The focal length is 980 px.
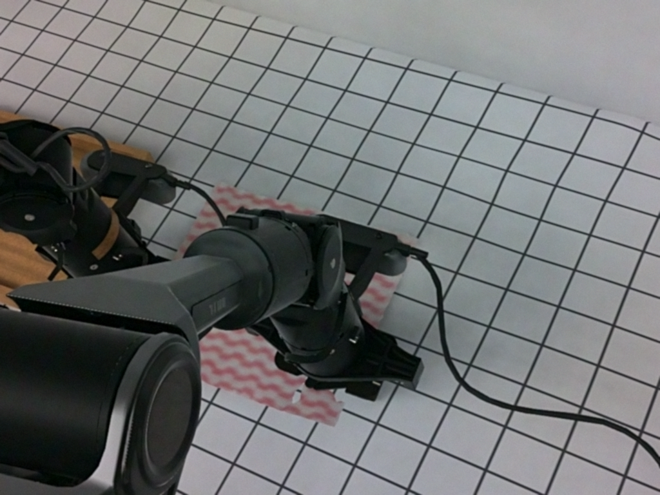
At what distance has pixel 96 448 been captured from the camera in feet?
1.17

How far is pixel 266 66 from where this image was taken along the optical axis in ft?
3.43

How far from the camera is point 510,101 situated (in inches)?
37.73

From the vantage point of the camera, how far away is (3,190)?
2.214 ft

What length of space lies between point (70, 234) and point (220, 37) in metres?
0.43

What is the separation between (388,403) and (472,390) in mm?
140

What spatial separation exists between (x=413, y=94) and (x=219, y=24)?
9.81 inches

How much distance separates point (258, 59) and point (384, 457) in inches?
18.55

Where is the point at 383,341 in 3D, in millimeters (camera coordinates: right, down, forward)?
(40, 71, 743)

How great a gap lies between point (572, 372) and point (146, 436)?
513 mm

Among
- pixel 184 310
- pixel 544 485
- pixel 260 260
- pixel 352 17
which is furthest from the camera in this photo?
pixel 352 17

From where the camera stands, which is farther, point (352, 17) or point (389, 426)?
point (352, 17)

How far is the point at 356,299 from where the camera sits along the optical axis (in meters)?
0.72

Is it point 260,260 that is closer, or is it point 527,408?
point 260,260

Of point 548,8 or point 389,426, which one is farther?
point 548,8

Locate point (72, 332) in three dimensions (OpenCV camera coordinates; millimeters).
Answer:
(-99, 33, 377)

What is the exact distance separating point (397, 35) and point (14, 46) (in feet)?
1.48

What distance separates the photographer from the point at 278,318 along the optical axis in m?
0.65

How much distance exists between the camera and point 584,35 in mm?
872

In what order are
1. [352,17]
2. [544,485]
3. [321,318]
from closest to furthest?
[321,318], [544,485], [352,17]

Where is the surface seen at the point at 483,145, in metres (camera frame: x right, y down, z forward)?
(0.146, -0.097, 0.939)

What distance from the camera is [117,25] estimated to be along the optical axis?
112.1 centimetres

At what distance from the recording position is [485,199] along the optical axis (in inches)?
35.62
